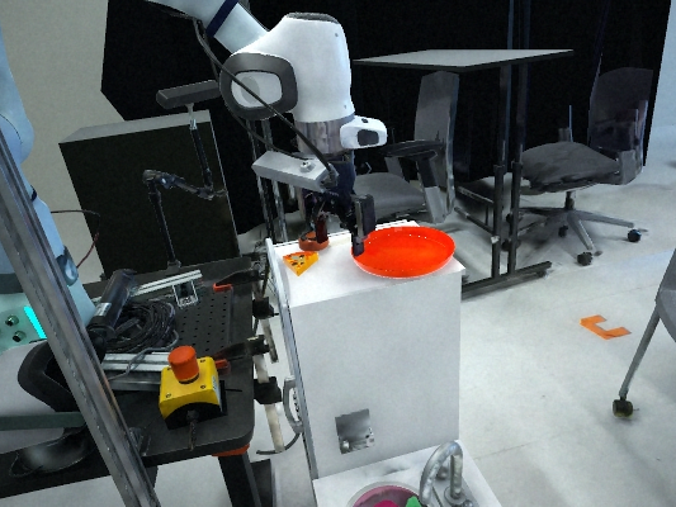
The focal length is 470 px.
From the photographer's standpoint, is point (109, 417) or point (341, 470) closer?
point (109, 417)

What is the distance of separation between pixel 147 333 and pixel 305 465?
845 mm

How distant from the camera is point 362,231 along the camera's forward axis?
2.315 ft

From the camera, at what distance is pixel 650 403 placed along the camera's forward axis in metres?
1.537

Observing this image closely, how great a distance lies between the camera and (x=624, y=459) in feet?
4.469

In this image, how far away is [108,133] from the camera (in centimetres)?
203.1

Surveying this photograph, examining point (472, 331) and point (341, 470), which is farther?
point (472, 331)

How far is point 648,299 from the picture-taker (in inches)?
81.07

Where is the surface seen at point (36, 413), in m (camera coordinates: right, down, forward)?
(-0.356, 0.189, 0.561)

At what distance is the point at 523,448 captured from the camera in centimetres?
143.5

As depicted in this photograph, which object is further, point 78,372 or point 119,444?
point 119,444

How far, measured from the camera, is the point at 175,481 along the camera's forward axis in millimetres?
1463

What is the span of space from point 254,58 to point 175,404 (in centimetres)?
47.8

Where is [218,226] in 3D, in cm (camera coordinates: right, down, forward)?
(-56.2, -12.9, 224.0)

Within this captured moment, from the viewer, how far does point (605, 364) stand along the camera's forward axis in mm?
1724

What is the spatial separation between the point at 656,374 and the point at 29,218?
189.8 cm

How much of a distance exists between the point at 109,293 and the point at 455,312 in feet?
2.091

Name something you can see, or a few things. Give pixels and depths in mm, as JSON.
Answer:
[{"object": "yellow emergency stop box", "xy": [190, 393], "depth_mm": 655}, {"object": "red plate", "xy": [428, 252], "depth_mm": 847}, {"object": "orange pizza slice toy", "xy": [294, 260], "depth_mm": 849}]
